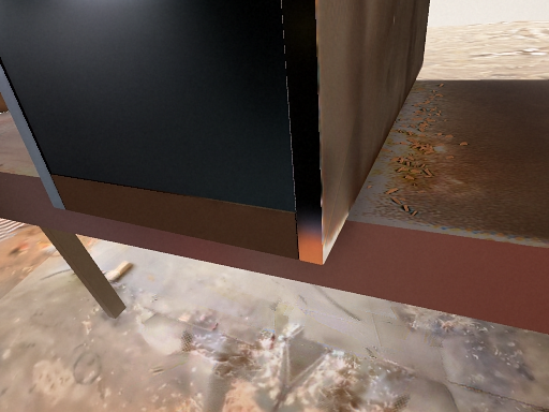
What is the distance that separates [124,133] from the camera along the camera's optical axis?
16.4 cm

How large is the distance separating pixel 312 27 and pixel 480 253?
0.404 feet

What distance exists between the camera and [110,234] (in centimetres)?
26.6

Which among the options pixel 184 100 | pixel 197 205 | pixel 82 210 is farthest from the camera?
pixel 82 210

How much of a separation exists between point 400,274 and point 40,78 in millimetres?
197

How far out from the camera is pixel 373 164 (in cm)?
23.3

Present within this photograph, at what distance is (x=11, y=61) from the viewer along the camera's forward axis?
0.563 feet

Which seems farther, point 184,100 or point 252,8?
point 184,100

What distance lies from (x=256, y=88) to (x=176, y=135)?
0.147ft

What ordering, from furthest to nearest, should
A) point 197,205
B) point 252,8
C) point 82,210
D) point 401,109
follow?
point 401,109, point 82,210, point 197,205, point 252,8

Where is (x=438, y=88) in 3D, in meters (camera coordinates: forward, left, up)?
(0.370, -0.165, 0.118)

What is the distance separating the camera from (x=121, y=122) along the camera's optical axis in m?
0.16

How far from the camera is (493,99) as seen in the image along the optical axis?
324 mm

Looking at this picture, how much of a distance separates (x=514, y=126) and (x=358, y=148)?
0.16m

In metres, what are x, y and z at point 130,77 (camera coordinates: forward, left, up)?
(0.147, 0.058, 0.051)

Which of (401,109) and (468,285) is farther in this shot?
(401,109)

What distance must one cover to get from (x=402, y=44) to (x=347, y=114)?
157 mm

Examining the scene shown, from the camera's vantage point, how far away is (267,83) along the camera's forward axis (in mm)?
123

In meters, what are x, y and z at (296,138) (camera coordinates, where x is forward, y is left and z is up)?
(0.128, -0.008, 0.023)

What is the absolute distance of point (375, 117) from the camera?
215mm

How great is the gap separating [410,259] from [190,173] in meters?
0.11

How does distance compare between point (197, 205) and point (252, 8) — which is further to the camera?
point (197, 205)

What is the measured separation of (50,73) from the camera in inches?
6.48
